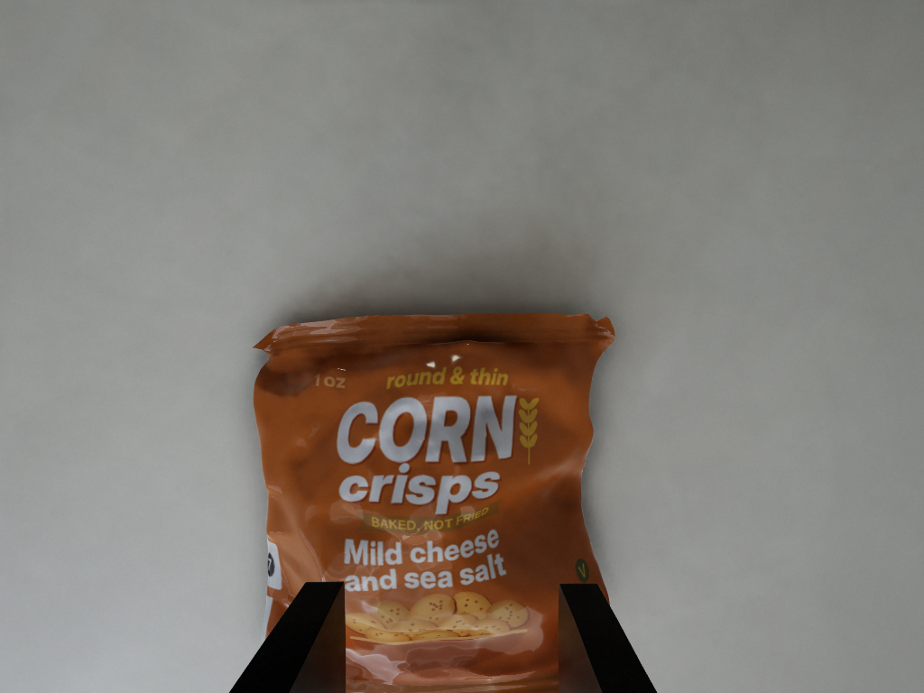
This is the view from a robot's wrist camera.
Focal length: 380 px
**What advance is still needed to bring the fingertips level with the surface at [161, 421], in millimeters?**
92 mm from the fingertips.

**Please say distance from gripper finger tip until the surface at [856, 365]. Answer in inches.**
Approximately 8.3 in.

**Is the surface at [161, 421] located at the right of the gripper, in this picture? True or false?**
False.

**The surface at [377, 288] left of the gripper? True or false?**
True.

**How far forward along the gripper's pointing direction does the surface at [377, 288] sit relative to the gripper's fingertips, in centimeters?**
Approx. 9.5 cm.

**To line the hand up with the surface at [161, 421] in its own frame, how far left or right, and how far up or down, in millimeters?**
Move 126 mm left and 18 mm up.

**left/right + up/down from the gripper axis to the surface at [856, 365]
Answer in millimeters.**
Shift 181 mm right and 41 mm up.

